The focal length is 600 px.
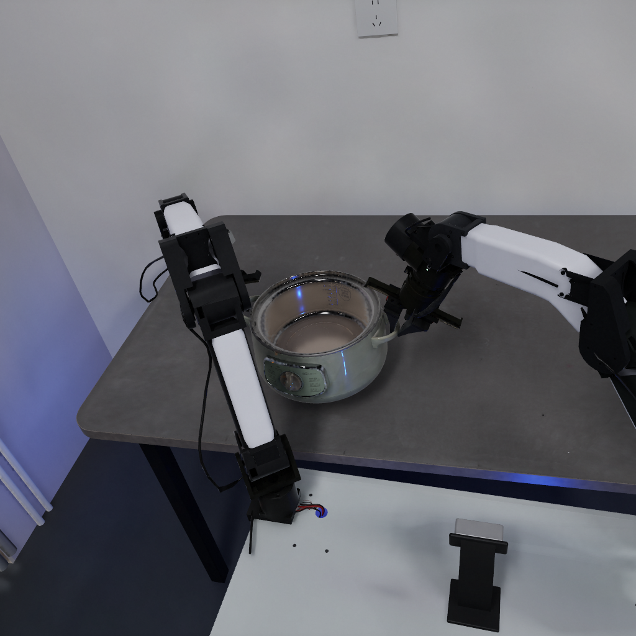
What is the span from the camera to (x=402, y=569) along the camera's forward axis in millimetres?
856

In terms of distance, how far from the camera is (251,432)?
2.777 feet

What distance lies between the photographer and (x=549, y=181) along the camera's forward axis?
56.65 inches

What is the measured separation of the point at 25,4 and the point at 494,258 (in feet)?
4.303

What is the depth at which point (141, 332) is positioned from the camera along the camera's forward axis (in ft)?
4.465

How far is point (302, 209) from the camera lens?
5.398 ft

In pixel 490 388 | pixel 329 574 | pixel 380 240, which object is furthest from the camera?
pixel 380 240

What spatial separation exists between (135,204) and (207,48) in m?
0.536

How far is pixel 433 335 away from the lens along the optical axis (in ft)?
4.017

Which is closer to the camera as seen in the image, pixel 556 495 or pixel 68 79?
pixel 68 79

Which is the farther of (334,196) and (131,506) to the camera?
(131,506)

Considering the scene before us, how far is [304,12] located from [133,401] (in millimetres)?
900

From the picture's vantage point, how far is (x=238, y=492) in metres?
1.896

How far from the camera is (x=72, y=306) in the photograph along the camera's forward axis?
203.4 centimetres

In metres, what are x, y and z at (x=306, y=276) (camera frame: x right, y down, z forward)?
(-0.022, -0.080, 1.170)

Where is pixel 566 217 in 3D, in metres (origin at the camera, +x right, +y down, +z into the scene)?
(0.605, -0.246, 1.473)

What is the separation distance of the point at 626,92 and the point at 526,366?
64.1 centimetres
